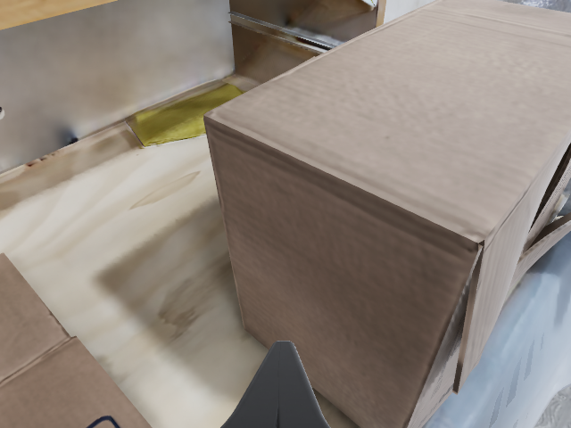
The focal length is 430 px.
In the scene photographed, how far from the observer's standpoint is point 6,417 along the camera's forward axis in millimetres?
314

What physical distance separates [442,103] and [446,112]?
0.01 m

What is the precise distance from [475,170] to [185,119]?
54.6 cm

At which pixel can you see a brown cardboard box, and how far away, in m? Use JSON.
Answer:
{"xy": [421, 180], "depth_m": 0.193}

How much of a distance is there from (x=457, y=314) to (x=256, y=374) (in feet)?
0.48

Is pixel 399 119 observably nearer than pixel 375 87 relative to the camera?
Yes

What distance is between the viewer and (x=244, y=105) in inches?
9.81

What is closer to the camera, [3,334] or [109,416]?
[109,416]

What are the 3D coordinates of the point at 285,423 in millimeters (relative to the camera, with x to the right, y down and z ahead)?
(0, 33, 68)

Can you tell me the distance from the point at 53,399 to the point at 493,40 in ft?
1.40

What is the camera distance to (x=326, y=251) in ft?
0.76

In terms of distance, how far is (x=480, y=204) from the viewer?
180mm

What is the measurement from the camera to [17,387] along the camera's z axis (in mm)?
334

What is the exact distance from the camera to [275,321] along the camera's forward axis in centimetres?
33.1

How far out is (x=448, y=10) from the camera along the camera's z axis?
0.37 meters

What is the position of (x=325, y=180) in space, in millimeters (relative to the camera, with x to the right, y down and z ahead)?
(19, -16, 203)

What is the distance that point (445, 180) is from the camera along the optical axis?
0.19 metres

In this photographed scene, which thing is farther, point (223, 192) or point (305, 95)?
point (223, 192)
